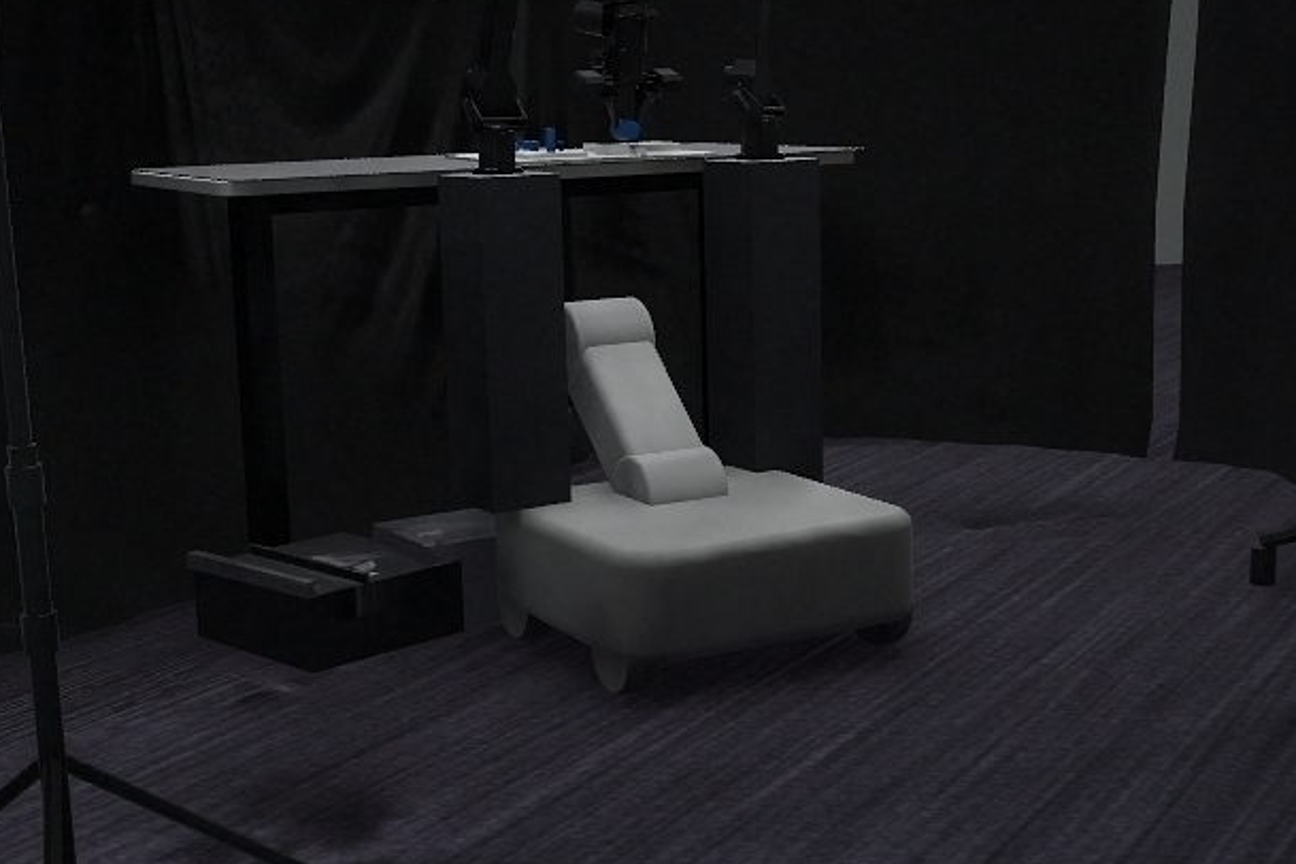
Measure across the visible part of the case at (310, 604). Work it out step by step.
Physical span ≈ 43.9 cm
Opposite edges: (195, 618), (461, 586)
Span in pixels = √((461 − 195)² + (618 − 586)²) = 268 px
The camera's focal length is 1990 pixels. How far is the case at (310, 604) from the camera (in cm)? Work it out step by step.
Distance = focal length × physical span ÷ span in pixels = 1990 × 43.9 ÷ 268 = 326.0 cm
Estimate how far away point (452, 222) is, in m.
3.073
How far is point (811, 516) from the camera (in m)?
3.009
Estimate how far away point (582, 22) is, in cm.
343.5
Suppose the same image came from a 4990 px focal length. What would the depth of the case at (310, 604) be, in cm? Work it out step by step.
Distance = focal length × physical span ÷ span in pixels = 4990 × 43.9 ÷ 268 = 817.4 cm
